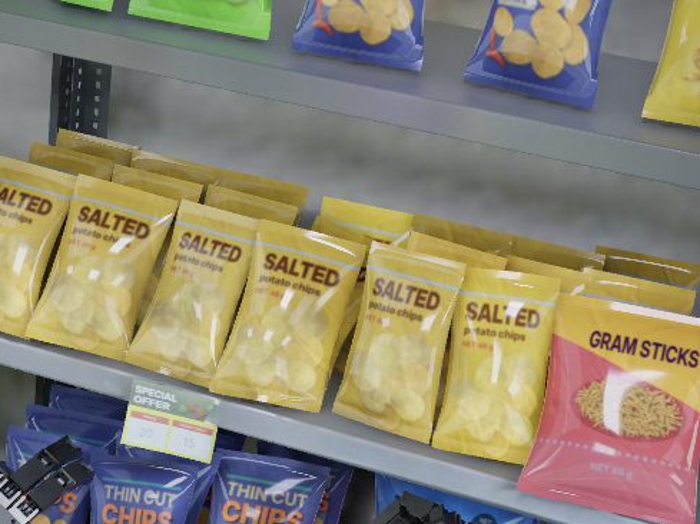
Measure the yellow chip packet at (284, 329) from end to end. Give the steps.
Real span ≈ 19.6 cm
Edge pixels: (263, 402), (313, 231)
Span in pixels = sqrt((313 - 263)^2 + (402 - 231)^2) = 178 px
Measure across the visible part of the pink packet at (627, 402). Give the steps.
Real span ≈ 21.3 cm
Edge pixels: (604, 510), (648, 309)
Span in pixels = sqrt((648 - 604)^2 + (510 - 309)^2) = 206 px
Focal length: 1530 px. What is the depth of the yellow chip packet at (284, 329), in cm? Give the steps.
Distance = focal length * real span / span in pixels = 1530 * 19.6 / 178 = 168.5 cm
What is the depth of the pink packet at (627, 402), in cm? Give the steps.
Distance = focal length * real span / span in pixels = 1530 * 21.3 / 206 = 158.2 cm
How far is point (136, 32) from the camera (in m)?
1.602
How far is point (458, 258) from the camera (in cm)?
167.2
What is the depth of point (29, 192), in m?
1.773
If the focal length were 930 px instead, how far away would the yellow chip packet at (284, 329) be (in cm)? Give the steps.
Distance = focal length * real span / span in pixels = 930 * 19.6 / 178 = 102.4 cm
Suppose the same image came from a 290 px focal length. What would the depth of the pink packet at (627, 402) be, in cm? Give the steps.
Distance = focal length * real span / span in pixels = 290 * 21.3 / 206 = 30.0 cm
